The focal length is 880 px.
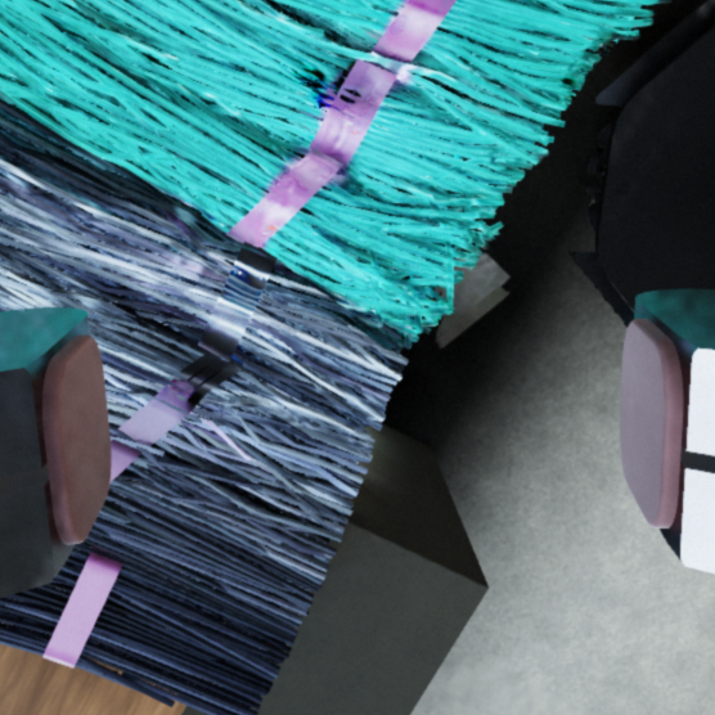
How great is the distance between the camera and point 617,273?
38.68 inches

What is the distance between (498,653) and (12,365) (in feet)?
4.622

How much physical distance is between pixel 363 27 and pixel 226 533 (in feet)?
0.681

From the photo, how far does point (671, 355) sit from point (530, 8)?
0.234m

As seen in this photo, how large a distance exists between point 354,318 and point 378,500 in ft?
2.223

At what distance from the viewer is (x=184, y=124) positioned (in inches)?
12.42

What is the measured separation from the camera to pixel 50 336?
0.461ft

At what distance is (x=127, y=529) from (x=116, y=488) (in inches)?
0.83

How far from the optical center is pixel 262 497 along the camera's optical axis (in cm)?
36.4

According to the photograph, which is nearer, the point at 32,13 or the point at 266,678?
the point at 32,13

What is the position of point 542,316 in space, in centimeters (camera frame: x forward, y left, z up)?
(127.1, -26.7, 5.9)

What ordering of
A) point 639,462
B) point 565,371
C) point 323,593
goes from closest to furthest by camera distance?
point 639,462 < point 323,593 < point 565,371

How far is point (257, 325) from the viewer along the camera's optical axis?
335 millimetres

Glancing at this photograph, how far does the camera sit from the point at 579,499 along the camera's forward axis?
4.449 ft

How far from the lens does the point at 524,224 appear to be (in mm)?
1232

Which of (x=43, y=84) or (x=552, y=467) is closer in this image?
(x=43, y=84)

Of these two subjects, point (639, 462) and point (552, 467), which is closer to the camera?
point (639, 462)

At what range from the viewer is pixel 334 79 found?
1.066 ft

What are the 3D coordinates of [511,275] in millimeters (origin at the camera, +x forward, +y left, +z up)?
(1251, -219, 116)

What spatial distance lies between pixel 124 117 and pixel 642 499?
0.242 meters

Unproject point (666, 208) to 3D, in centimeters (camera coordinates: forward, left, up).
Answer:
(96.7, -34.1, 16.4)

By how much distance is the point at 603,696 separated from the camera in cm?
145.8

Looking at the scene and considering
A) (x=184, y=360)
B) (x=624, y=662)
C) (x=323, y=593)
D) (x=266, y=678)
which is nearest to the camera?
(x=184, y=360)
